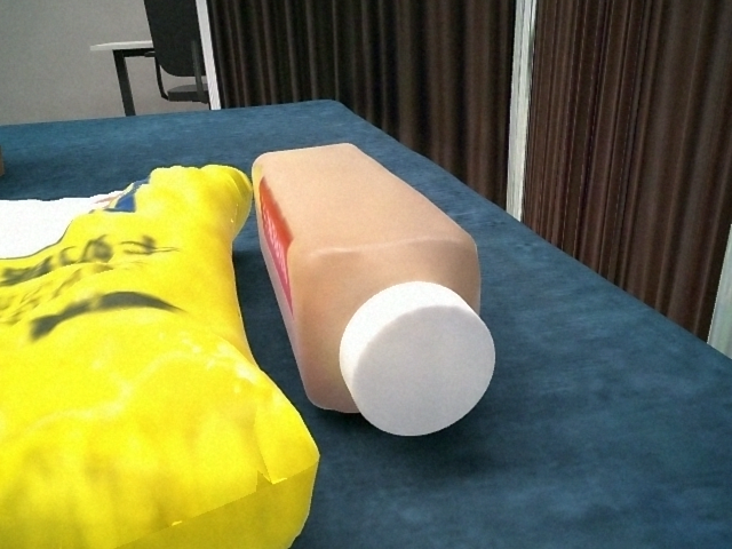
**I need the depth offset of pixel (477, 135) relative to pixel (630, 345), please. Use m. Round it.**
0.66 meters.

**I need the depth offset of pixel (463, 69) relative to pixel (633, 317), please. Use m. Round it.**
0.61 meters.

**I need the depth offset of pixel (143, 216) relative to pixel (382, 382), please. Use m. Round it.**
0.04 meters.

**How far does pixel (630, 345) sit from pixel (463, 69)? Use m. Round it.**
0.71 meters.

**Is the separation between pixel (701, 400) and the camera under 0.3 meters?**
Yes.

